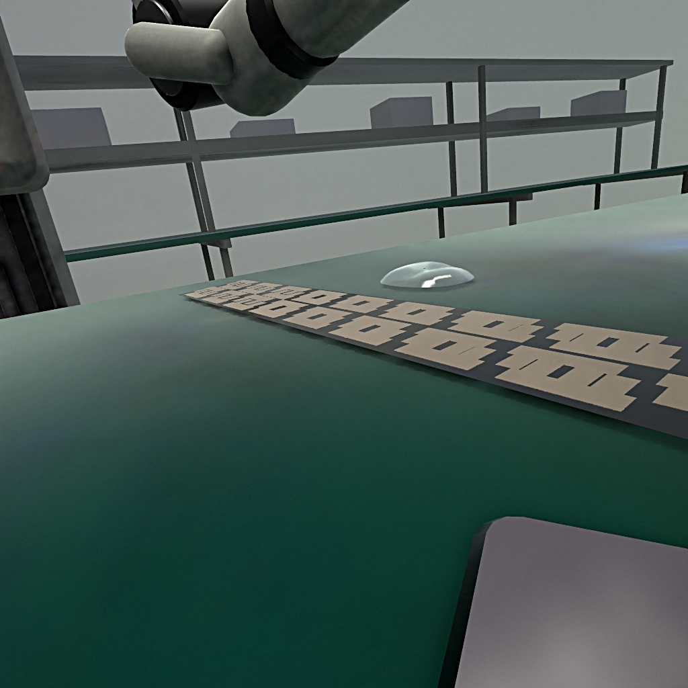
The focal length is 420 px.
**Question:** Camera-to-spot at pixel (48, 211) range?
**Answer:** 53.0 cm

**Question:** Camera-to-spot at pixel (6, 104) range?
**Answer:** 34.0 cm

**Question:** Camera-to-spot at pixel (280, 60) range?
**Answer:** 26.9 cm

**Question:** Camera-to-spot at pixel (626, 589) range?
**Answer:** 3.9 cm

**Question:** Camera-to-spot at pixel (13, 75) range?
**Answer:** 36.3 cm

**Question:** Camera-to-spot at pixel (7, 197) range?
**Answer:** 43.8 cm

